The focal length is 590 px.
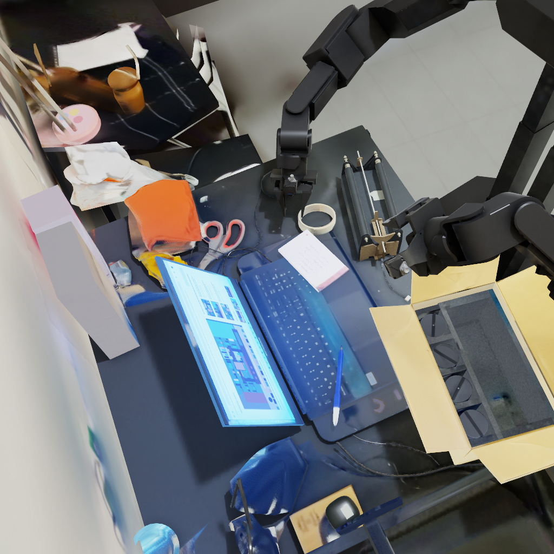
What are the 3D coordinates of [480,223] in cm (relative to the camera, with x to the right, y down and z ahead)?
(27.0, -7.1, 78.3)

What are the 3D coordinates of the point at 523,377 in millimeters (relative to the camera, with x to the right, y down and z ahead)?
(457, 186, 1090)

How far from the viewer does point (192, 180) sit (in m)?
1.589

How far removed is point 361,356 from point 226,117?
1204 millimetres

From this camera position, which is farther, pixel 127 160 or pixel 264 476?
pixel 127 160

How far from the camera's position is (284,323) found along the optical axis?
1.230 m

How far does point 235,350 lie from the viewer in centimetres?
110.4

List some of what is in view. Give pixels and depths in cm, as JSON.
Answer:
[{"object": "cream tape roll", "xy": [321, 207], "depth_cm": 139.0}, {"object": "tall box", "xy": [81, 269], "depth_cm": 102.2}, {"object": "laptop", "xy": [276, 296], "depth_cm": 126.2}]

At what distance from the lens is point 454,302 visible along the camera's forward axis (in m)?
1.141

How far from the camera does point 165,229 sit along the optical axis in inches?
52.21

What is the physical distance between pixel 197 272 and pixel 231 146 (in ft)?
2.170

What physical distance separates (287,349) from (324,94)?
22.24 inches

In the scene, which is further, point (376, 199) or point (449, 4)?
point (376, 199)

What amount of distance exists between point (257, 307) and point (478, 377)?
468mm

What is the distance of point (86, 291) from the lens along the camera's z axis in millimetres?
1022

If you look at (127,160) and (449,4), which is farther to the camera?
(127,160)

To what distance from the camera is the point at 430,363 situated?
41.69 inches

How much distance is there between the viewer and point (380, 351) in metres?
1.186
